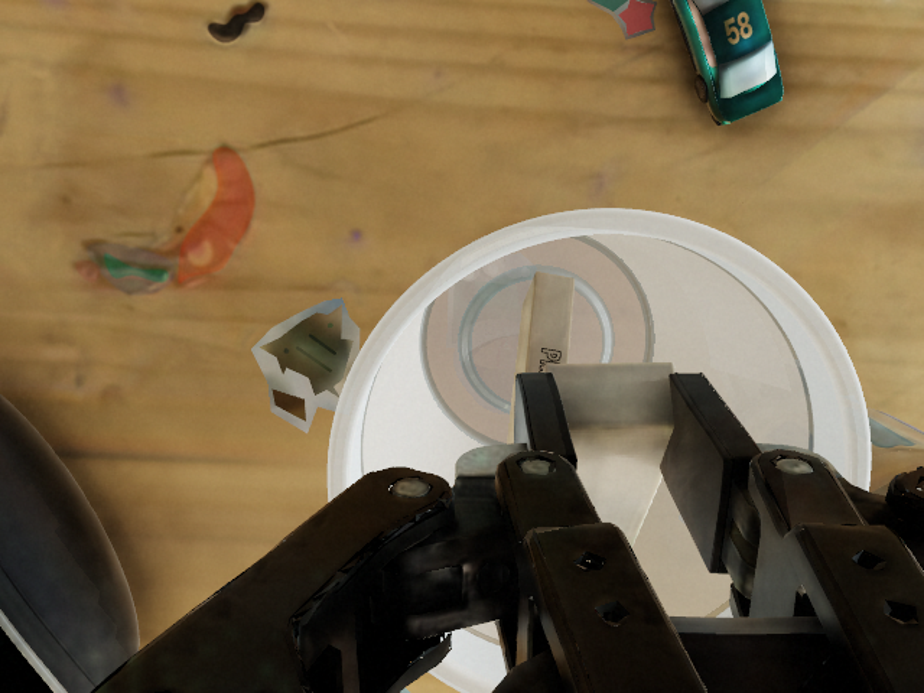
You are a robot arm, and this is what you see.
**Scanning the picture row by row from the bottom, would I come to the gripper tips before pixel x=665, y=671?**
No.

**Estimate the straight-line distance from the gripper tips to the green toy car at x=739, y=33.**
16.6 cm.

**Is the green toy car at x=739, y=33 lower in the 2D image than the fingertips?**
No.

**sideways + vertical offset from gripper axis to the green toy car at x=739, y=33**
6.2 cm to the right, 7.1 cm up.

